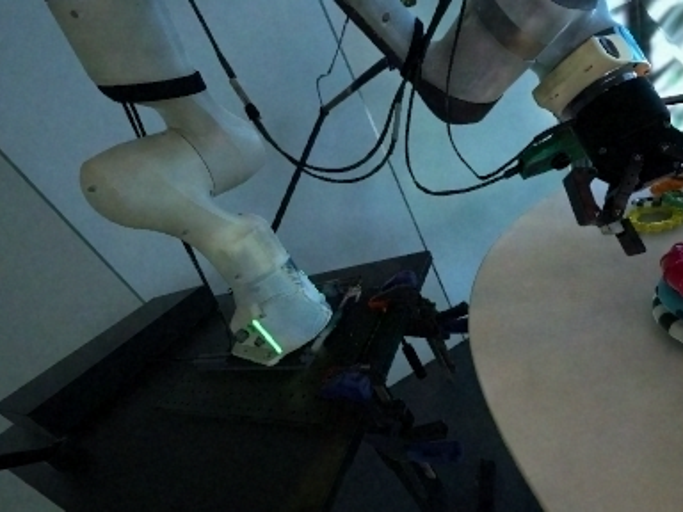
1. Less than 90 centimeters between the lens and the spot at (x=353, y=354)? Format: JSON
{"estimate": true}
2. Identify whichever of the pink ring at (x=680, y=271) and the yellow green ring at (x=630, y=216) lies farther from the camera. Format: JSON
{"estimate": "yellow green ring"}
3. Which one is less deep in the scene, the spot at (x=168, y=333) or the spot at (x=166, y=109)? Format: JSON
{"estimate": "spot at (x=166, y=109)"}
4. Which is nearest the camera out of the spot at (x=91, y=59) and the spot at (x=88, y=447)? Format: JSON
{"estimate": "spot at (x=91, y=59)"}
